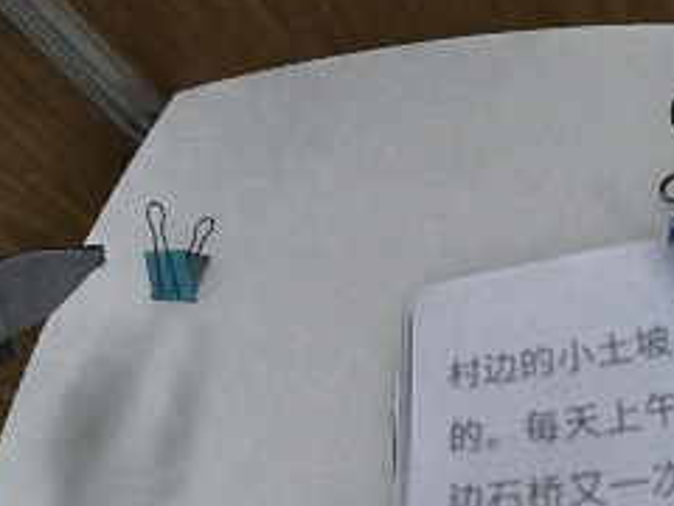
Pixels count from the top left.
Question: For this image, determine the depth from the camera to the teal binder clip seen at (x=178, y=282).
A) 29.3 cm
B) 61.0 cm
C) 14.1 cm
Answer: A

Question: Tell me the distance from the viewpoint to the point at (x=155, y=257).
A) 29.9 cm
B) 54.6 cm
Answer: A

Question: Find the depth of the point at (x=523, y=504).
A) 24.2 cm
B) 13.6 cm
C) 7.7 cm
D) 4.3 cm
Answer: B

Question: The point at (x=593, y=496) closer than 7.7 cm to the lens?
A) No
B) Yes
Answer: A

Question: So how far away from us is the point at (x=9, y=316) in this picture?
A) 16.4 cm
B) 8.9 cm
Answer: A

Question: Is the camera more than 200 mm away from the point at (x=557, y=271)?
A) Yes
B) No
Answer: B

